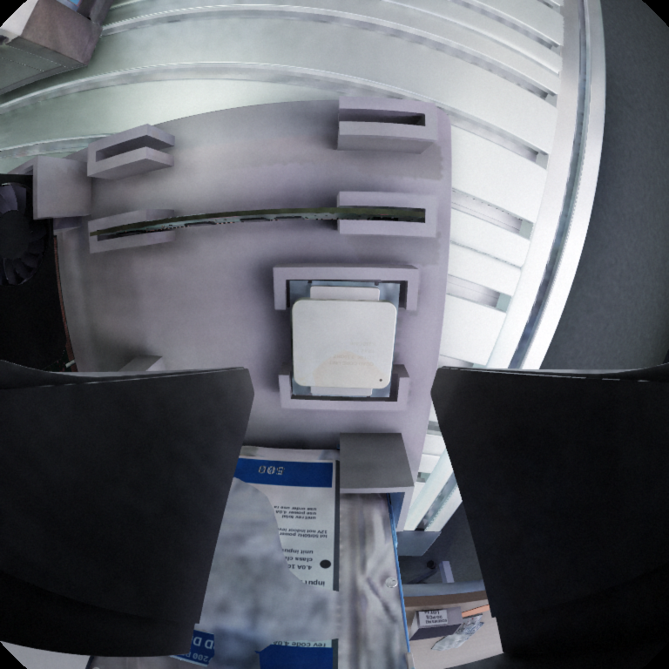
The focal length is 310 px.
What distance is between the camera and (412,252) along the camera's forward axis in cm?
13.0

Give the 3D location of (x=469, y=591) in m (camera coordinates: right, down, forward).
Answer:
(0.284, 0.542, 0.462)

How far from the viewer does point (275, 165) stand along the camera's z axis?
11.8cm

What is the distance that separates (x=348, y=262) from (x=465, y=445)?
0.09 metres

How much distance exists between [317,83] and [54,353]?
0.19 m

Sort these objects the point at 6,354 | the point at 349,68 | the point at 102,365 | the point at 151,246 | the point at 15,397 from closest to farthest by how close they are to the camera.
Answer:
the point at 15,397 → the point at 6,354 → the point at 349,68 → the point at 151,246 → the point at 102,365

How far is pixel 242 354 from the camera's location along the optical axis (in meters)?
0.15

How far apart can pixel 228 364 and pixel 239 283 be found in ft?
0.14

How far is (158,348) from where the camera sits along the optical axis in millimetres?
148

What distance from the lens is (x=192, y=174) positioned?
0.12 metres

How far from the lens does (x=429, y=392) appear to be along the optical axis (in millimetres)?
153

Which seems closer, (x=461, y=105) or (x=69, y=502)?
(x=69, y=502)

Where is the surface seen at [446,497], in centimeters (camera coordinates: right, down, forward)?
(8.1, 11.7, 19.5)

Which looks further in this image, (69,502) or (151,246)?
(151,246)

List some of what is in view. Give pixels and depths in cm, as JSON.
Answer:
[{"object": "silver cpu", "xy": [350, 353], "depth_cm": 13.0}, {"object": "ram stick", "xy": [350, 212], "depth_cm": 9.8}, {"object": "small box", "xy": [435, 618], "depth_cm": 39.7}]

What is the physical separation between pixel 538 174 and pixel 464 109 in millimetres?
50

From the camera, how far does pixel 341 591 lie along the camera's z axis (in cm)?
8.3

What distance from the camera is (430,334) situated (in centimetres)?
14.3
